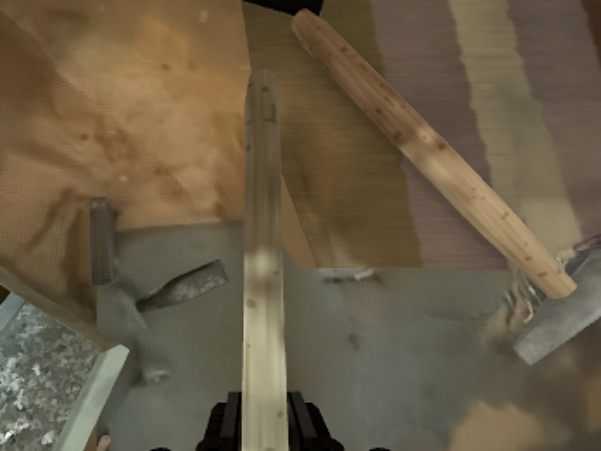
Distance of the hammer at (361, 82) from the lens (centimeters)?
25.3

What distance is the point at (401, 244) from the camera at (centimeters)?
24.9

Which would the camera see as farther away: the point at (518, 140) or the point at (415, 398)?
point at (518, 140)

